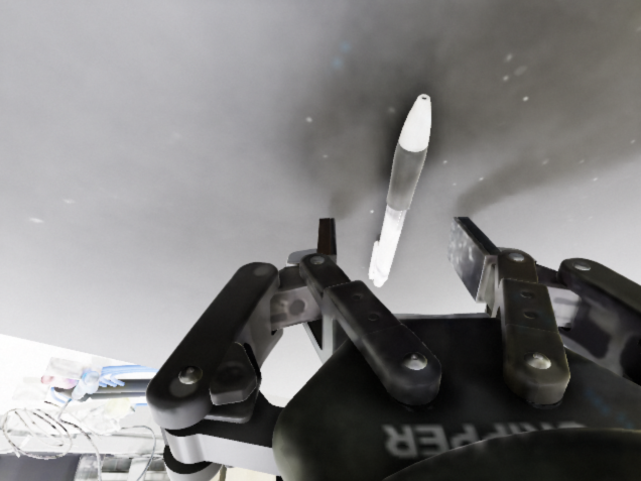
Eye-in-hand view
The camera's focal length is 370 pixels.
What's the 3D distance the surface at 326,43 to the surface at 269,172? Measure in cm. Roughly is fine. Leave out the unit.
6
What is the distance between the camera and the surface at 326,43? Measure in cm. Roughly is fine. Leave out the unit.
11
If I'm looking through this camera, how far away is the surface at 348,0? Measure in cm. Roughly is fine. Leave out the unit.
10
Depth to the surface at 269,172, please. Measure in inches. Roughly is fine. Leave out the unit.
6
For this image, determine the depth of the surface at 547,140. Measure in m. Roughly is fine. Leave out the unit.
0.14
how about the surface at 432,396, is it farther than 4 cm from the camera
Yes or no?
Yes
